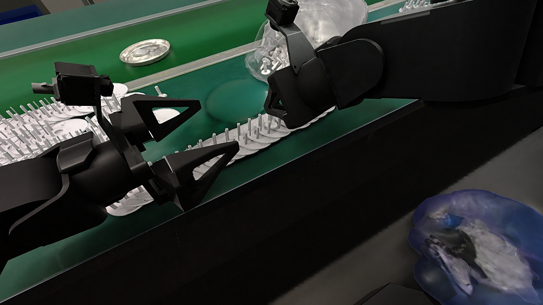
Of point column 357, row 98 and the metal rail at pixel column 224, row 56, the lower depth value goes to point column 357, row 98.
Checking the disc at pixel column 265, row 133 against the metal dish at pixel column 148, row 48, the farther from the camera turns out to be the metal dish.
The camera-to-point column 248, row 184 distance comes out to 0.313 m.
